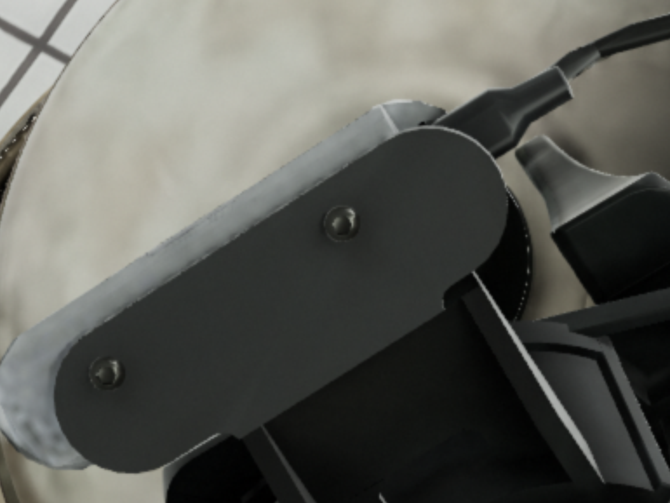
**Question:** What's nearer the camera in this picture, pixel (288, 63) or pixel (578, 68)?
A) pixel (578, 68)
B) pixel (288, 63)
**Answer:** A) pixel (578, 68)

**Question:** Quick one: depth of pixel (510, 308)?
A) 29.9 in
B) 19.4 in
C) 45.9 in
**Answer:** A) 29.9 in

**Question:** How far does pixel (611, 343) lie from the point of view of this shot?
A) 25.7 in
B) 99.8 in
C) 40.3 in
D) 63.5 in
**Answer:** A) 25.7 in

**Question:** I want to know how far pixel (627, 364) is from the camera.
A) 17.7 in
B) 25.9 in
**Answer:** B) 25.9 in

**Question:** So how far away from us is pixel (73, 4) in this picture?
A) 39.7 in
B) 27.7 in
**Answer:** A) 39.7 in

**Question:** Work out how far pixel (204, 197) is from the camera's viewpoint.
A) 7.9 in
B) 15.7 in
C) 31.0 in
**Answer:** C) 31.0 in

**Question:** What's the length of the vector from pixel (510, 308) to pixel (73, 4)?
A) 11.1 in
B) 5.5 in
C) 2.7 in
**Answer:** A) 11.1 in

